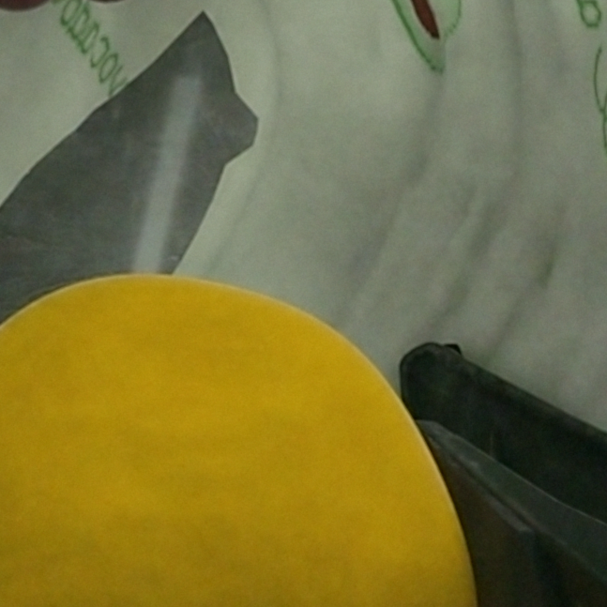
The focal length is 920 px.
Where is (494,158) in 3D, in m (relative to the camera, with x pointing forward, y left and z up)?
(0.267, -0.054, 0.042)

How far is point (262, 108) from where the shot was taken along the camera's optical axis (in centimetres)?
31.3

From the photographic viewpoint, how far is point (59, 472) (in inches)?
3.65

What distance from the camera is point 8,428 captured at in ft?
0.316

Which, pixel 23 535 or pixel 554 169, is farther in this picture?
pixel 554 169

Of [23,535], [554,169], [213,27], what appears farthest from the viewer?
[213,27]

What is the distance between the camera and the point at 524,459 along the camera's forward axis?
0.759 ft

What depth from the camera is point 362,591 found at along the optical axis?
0.093 metres

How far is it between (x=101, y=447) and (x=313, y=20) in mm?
220

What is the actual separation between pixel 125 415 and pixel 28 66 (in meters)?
0.192

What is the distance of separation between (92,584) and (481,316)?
0.625ft

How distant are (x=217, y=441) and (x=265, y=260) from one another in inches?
8.82

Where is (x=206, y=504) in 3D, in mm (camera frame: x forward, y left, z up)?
(91, 10, -19)

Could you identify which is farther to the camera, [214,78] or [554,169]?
[214,78]

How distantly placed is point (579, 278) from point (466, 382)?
0.040 metres

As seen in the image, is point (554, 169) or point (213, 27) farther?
point (213, 27)

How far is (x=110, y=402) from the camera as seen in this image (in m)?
0.096

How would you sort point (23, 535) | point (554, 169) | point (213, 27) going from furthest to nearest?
1. point (213, 27)
2. point (554, 169)
3. point (23, 535)

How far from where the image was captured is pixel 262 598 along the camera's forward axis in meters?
0.090

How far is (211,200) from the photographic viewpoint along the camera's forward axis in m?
0.316

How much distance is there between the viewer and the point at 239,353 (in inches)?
4.00

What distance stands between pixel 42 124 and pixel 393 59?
10.7cm

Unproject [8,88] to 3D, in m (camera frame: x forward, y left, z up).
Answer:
(0.257, 0.086, 0.062)
